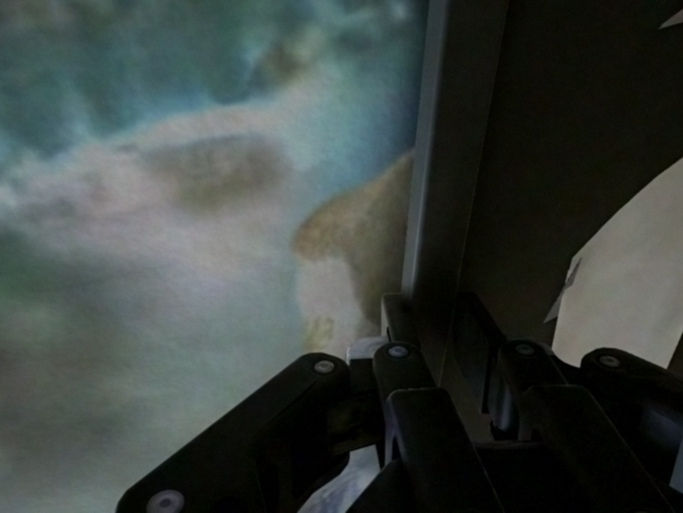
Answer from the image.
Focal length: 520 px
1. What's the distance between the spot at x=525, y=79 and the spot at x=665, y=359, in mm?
191 millimetres.
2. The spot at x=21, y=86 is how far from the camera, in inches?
4.0 inches.
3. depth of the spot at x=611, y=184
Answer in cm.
18.1 centimetres.
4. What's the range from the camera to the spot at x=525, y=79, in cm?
14.1 centimetres.
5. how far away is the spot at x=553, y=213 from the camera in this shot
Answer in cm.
17.7 centimetres.
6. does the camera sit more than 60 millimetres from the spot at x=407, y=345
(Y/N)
Y.
